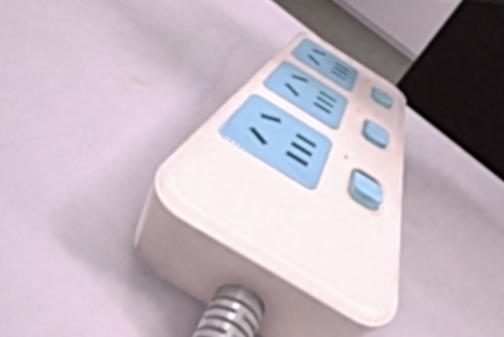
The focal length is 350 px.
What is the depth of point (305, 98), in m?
0.139
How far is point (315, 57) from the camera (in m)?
0.171
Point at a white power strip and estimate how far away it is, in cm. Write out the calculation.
Position in the image: (278, 190)
Edge pixels: (200, 126), (387, 322)
Span in the image = sqrt((387 - 200)**2 + (322 - 126)**2) = 271 px
True span ~ 7.2 cm
Distance from the camera = focal length * true span / span in the image = 350 * 7.2 / 271 = 9.3 cm
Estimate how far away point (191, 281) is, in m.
0.091
